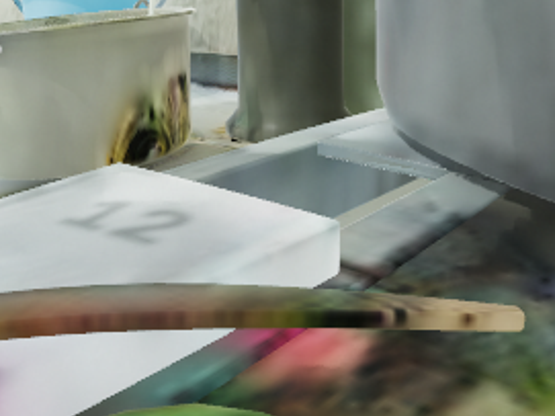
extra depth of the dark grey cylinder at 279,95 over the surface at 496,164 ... 70 centimetres.
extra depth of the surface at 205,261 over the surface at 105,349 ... 3 centimetres.
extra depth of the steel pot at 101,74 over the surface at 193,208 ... 64 centimetres.
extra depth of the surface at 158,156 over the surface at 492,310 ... 81 centimetres.
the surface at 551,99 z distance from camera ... 21 centimetres.
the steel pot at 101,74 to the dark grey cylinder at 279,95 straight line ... 26 centimetres.
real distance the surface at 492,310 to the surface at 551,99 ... 12 centimetres.
